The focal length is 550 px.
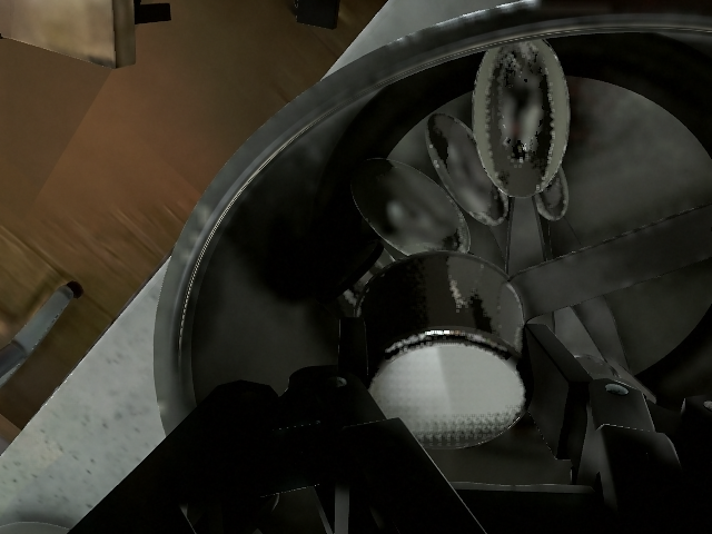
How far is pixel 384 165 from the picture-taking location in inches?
7.50

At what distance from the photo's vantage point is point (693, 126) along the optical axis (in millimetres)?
166

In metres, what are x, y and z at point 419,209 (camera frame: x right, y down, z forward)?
(0.022, -0.019, 0.186)

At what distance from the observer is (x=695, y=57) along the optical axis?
0.152m

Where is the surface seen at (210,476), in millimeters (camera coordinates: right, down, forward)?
(-24, 35, 91)

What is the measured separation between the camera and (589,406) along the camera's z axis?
0.381 feet

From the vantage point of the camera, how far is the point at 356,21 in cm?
103.6

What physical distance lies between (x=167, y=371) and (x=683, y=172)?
0.162 meters

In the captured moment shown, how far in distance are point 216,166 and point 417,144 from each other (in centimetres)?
112.0

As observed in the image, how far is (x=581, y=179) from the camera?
18.0 cm

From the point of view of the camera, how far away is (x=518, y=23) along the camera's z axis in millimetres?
75

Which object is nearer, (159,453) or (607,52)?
(159,453)

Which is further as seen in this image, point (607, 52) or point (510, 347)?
point (607, 52)

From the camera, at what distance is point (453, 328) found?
13.5 centimetres

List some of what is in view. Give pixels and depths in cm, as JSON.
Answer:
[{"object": "silver measuring spoon", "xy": [470, 359], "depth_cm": 13.7}, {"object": "small spoon", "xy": [490, 159], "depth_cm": 17.5}]

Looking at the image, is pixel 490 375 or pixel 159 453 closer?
pixel 159 453

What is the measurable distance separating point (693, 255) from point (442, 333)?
3.19 inches

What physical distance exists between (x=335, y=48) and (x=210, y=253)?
104.6 centimetres
